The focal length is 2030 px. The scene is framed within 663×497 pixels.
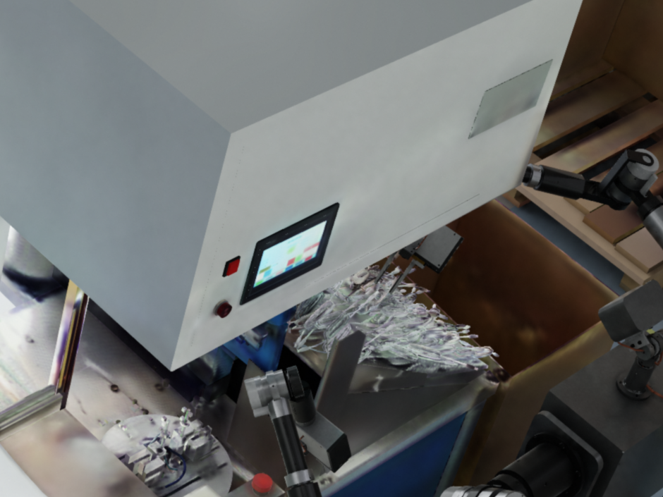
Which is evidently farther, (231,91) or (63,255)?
(63,255)

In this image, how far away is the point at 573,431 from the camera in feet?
12.05

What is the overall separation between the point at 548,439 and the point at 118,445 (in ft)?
2.64

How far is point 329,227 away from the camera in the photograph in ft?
11.23

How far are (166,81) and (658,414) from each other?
3.917ft

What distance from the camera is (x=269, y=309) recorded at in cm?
345.7

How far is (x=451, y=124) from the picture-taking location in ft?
11.61

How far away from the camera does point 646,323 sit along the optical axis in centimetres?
362.4

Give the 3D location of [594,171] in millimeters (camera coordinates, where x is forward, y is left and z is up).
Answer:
(5891, -765, 223)

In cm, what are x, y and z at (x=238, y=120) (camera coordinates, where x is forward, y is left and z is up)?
(303.3, 13.9, 19.2)

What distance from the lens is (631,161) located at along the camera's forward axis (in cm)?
407.9

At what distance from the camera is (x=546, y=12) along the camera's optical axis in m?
3.55

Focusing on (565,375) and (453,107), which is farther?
(565,375)

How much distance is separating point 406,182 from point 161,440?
2.359 ft

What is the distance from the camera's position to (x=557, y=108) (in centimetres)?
583.6

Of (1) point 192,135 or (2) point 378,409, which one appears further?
(2) point 378,409

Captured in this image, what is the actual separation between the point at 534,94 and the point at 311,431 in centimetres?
76.9
